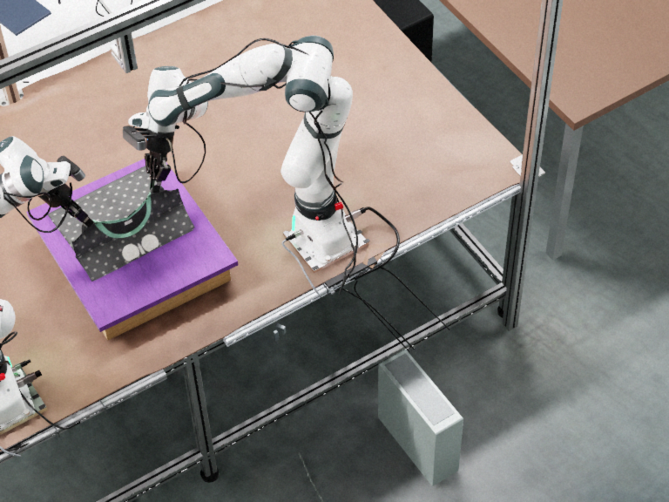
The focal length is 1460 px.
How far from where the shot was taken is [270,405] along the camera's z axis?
485.4cm

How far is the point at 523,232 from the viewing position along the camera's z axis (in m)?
4.596

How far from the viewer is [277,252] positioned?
14.126 feet

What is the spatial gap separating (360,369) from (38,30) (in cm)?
157.3

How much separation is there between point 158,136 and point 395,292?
136.3 cm

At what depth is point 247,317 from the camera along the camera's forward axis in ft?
13.657

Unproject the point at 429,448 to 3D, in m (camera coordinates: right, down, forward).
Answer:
(0.292, 0.610, 4.511)

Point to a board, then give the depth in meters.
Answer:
(145, 294), 4.095 meters

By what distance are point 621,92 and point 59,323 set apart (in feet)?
6.292

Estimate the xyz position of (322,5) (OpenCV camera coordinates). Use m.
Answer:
(-0.040, -0.832, 4.952)

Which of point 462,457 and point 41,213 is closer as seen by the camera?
point 41,213

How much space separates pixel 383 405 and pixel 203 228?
2.987 feet

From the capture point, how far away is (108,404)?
4009 millimetres

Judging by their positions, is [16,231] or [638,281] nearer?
[16,231]

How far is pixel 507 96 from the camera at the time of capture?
570.1 centimetres

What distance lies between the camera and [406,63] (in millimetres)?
4776

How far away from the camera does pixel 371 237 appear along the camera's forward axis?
14.216 feet

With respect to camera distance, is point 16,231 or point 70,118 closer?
point 16,231
